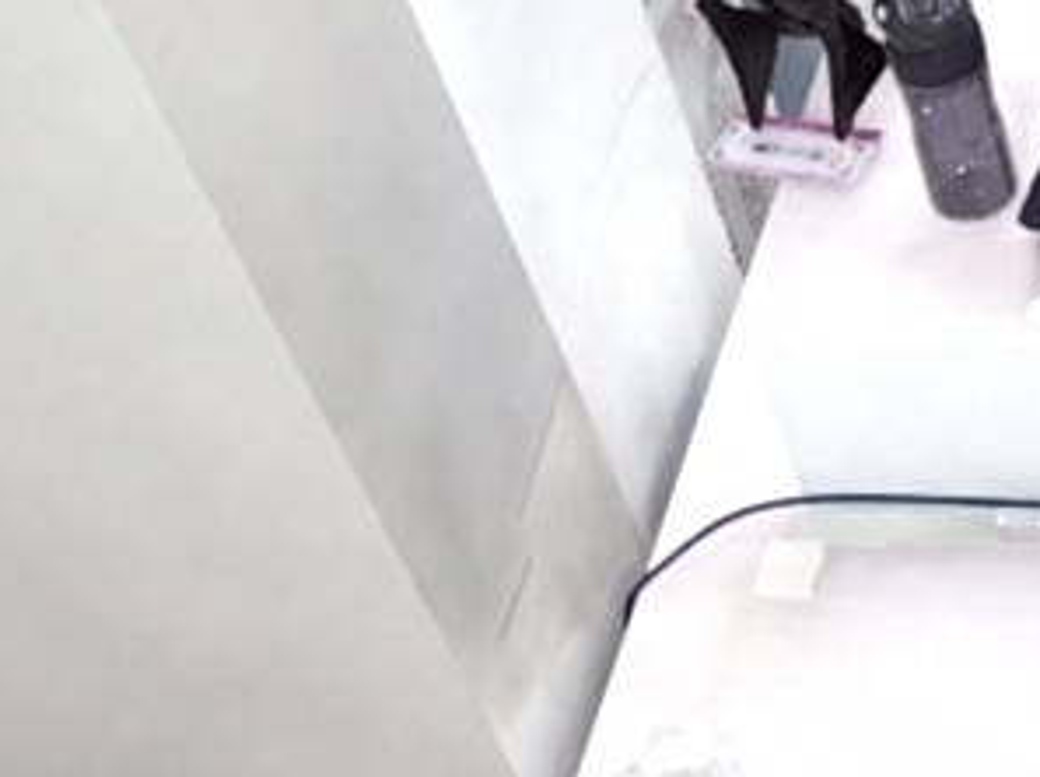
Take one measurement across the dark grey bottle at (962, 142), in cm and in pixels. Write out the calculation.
Real span ≈ 7.0 cm
Edge pixels: (914, 155), (1008, 131)
Apparent span = √((1008 - 914)² + (155 - 131)²) = 97 px
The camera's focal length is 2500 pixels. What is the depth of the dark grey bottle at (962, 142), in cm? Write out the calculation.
Depth = focal length · real span / apparent span = 2500 · 7.0 / 97 = 180.4 cm
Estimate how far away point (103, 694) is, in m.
1.598
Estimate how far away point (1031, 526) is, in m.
1.603
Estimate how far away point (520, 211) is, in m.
1.582
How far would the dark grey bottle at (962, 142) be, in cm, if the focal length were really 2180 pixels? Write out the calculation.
Depth = focal length · real span / apparent span = 2180 · 7.0 / 97 = 157.3 cm
